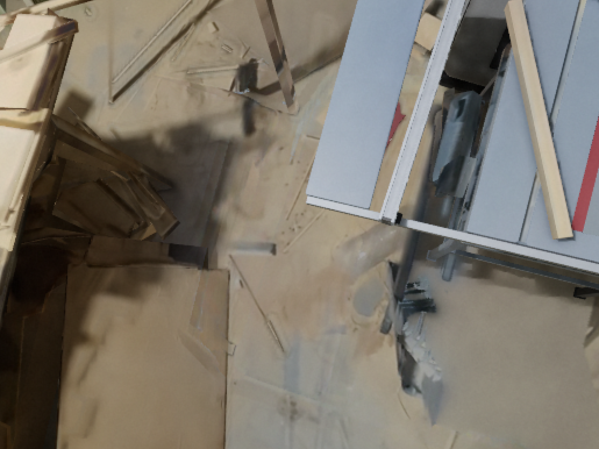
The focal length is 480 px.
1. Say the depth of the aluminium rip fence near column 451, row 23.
~94.4 cm
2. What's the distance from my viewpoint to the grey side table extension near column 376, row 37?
~101.4 cm
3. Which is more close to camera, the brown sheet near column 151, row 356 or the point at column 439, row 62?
the point at column 439, row 62
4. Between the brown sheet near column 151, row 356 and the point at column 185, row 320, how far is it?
~18.1 cm
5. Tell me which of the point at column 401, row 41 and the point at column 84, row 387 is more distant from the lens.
the point at column 84, row 387
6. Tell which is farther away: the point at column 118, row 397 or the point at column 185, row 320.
the point at column 185, row 320
